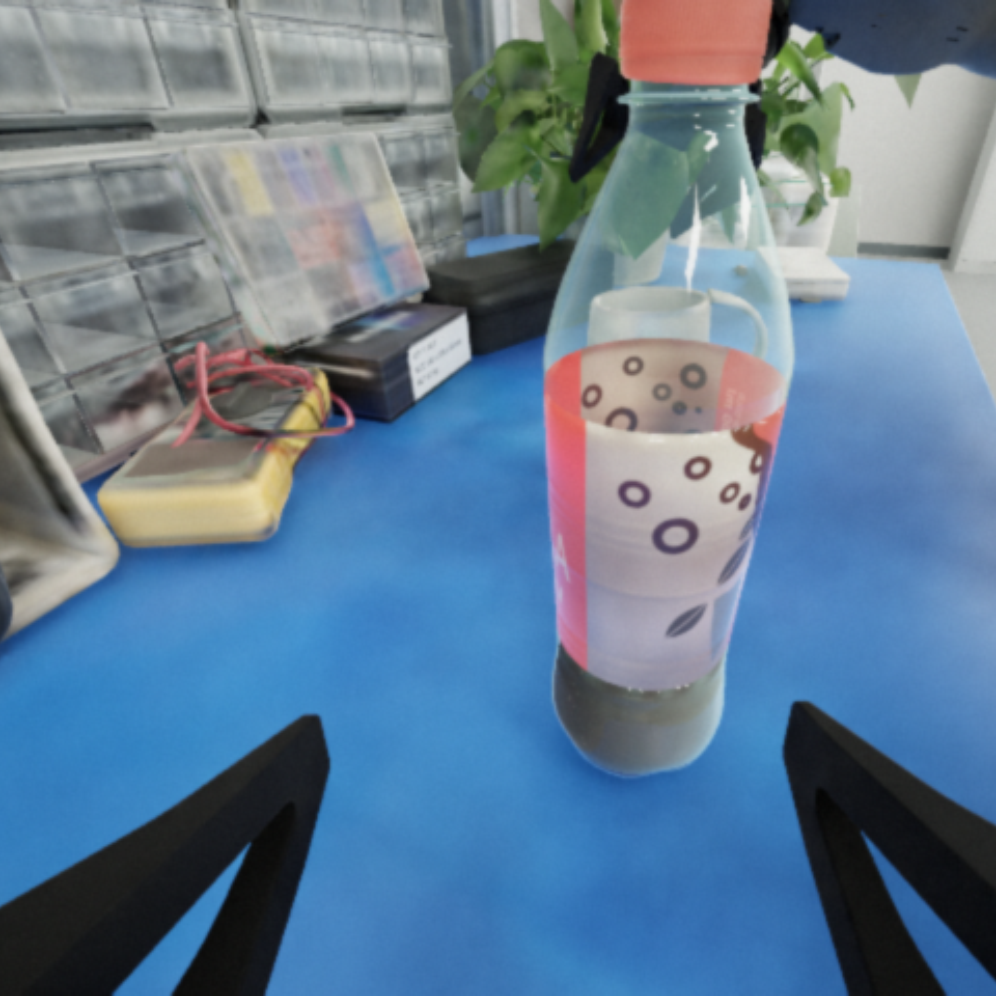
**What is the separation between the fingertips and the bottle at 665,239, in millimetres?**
Roughly 101 mm.

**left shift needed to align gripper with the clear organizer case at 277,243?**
Yes.

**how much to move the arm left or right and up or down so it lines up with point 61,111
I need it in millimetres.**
282 mm to the left, 144 mm up.

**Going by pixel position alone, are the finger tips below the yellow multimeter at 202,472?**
Yes.

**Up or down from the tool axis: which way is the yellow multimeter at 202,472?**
Down.

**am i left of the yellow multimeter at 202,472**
No.

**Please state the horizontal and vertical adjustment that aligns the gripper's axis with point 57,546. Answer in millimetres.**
261 mm to the left, 65 mm down.

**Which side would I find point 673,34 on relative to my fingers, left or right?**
Right.

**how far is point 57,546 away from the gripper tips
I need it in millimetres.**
Roughly 328 mm.

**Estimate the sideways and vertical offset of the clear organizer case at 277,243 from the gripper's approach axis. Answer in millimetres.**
202 mm to the left, 72 mm up.

